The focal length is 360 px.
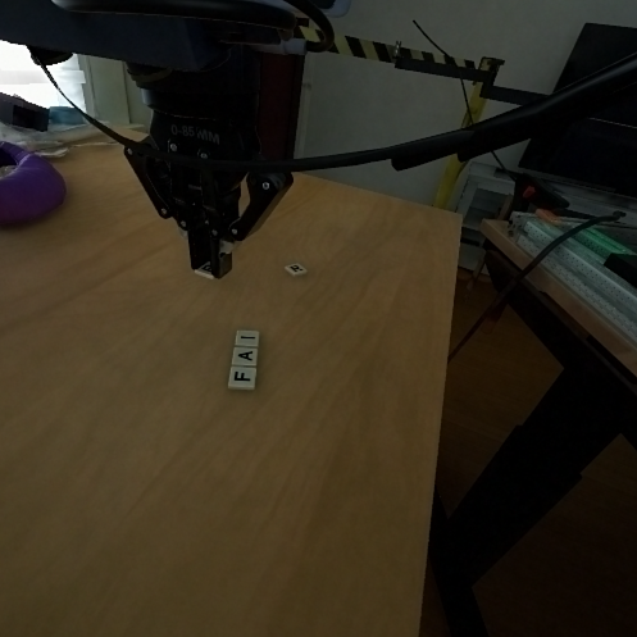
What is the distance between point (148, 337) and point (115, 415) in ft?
0.240

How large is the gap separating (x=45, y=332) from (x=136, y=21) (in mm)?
242

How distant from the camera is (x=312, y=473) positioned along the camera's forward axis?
0.719 ft

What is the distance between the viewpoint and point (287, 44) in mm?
184

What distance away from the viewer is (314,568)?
0.183m

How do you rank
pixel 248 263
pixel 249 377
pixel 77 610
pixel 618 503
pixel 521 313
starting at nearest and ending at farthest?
pixel 77 610
pixel 249 377
pixel 248 263
pixel 521 313
pixel 618 503

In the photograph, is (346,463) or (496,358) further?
(496,358)

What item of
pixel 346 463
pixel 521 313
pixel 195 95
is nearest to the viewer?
pixel 195 95

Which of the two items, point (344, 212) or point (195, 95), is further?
point (344, 212)

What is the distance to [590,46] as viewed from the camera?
4.652 feet

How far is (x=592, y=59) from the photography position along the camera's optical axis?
1.436 metres

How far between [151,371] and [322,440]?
0.428ft

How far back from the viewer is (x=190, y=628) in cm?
15.8

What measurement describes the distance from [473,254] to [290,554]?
1.955m

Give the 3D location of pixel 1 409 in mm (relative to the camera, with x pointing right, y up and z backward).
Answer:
(-194, -55, -216)

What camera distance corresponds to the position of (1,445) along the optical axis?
0.658 feet

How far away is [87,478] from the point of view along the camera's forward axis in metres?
0.195

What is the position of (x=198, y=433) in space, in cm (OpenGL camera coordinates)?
(-7.5, -7.1, -22.6)

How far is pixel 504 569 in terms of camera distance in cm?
91.2

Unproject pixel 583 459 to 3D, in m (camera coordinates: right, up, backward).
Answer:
(0.341, -0.180, -0.491)

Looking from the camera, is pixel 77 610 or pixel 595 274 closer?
pixel 77 610

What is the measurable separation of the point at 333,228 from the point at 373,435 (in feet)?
1.086

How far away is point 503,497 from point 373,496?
0.487 m
